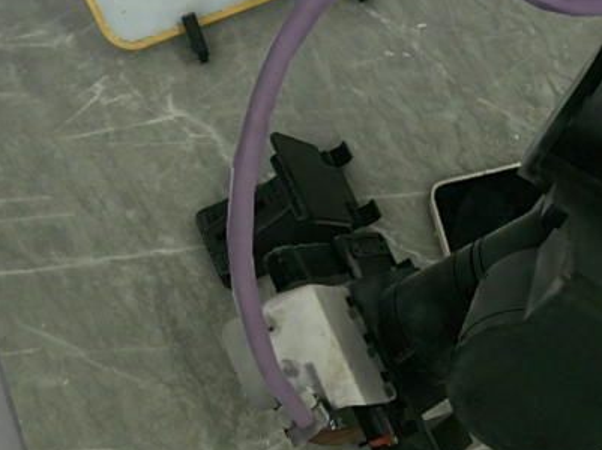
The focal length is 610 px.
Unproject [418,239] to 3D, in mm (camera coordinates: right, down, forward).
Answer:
(94, 12, 492)

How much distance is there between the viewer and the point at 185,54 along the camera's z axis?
0.55 metres

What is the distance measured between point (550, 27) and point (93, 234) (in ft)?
1.41

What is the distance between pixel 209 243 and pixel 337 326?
0.23m

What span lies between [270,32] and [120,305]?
26.9 centimetres

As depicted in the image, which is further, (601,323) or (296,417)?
(296,417)

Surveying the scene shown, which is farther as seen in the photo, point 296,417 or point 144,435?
point 144,435

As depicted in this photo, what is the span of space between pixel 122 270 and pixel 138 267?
0.01 meters

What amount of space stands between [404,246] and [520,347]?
0.30m

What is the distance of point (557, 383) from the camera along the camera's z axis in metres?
0.19

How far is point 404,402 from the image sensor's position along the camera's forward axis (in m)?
0.29

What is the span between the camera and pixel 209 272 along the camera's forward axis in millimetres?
491

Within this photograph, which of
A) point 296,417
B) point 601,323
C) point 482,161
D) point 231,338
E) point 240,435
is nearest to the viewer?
point 601,323

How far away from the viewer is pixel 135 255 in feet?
1.63

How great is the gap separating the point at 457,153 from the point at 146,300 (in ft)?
0.92

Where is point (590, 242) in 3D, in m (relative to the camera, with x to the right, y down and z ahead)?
(0.099, 0.006, 0.207)

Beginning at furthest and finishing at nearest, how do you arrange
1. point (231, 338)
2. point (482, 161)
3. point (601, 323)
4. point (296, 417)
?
point (482, 161) > point (231, 338) > point (296, 417) > point (601, 323)

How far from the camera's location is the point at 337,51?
21.30 inches

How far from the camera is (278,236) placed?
489 mm

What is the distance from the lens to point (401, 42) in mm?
541

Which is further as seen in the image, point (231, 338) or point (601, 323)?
point (231, 338)

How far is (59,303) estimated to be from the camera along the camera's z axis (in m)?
0.49

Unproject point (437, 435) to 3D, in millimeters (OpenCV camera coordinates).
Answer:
(77, 118, 337)
